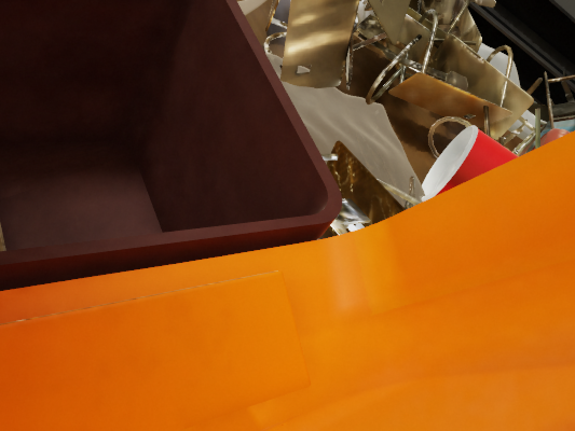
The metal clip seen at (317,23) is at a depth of 42.4 cm.
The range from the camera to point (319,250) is 19.8 cm.
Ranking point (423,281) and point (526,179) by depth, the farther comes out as point (423,281).
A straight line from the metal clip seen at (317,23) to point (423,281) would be 30.2 cm long.
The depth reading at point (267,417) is 14.0 cm.
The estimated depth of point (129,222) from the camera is 32.0 cm.
